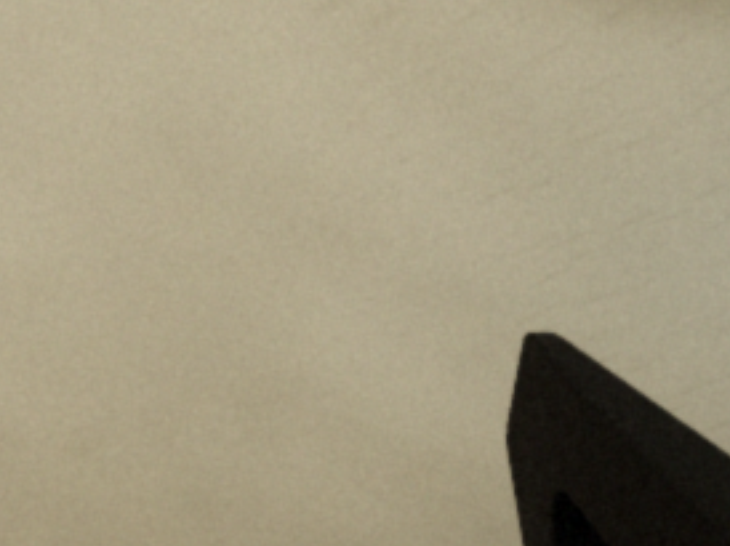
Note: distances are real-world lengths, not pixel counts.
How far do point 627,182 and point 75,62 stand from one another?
53.0 centimetres

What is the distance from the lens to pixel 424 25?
1.029 meters

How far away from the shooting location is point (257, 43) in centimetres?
102.2

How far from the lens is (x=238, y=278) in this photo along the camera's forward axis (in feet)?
3.865

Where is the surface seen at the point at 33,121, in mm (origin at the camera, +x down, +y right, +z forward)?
(-138, -304, 1044)

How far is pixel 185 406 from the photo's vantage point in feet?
4.186

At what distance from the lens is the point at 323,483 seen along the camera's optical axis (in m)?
1.365

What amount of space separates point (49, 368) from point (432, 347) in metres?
0.403

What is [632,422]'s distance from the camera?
0.095 metres

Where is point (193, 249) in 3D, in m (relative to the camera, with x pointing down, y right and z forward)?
(-0.023, -0.169, 1.151)

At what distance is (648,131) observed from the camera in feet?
3.679

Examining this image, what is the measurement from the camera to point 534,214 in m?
1.166

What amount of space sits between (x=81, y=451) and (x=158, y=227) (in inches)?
12.54

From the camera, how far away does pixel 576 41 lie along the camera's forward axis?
41.55 inches

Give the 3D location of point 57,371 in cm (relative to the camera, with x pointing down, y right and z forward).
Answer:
(10.6, -32.5, 123.0)
